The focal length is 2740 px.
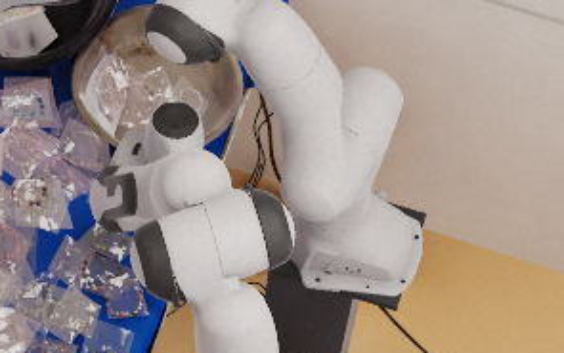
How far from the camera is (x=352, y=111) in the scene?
13.106 ft

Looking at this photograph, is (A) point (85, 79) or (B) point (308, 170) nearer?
(B) point (308, 170)

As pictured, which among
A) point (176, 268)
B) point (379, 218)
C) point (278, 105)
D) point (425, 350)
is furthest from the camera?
point (425, 350)

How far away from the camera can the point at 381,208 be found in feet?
13.957

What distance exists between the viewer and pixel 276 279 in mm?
4365

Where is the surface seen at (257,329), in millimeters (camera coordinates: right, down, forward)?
(-33, 201, 3602)

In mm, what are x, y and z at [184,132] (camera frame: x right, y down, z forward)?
(-142, -64, 3979)

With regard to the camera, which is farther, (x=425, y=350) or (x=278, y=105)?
(x=425, y=350)

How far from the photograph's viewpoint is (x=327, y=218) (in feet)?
13.069

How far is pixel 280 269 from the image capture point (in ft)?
14.098

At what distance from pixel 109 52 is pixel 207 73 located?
162 millimetres

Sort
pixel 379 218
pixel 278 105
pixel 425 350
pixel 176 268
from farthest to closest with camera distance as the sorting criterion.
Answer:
pixel 425 350 → pixel 379 218 → pixel 278 105 → pixel 176 268

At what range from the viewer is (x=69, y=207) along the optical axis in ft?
14.223

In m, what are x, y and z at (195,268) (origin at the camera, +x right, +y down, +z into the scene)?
(-0.113, 0.120, 3.588)

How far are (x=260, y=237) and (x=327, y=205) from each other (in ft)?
1.228

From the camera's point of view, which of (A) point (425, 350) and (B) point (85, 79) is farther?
(A) point (425, 350)

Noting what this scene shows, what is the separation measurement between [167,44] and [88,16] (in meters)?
0.674

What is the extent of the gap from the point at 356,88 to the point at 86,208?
55.8cm

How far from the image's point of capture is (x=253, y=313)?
359.6 centimetres

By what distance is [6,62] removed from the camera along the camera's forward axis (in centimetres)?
432.7

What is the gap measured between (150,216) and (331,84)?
330 mm

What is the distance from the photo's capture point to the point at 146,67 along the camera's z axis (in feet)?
14.588

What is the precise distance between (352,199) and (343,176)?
0.156 meters
